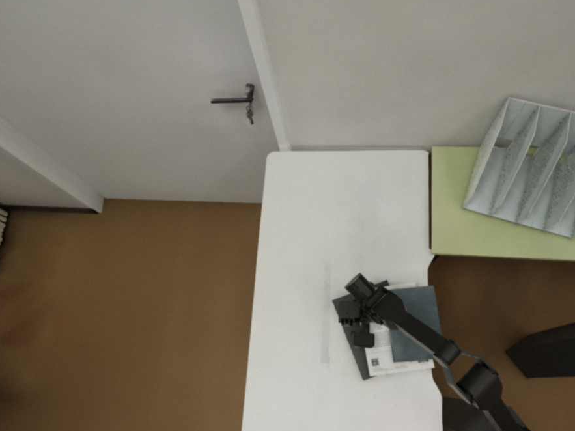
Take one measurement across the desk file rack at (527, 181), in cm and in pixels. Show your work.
Physical size ~ 34.8 cm
Opposite edges: (534, 228), (567, 110)
Size in the image = sqrt((567 - 534)**2 + (228 - 110)**2) = 123 px
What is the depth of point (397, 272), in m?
1.266
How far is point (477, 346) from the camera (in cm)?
183.5
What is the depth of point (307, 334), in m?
1.243
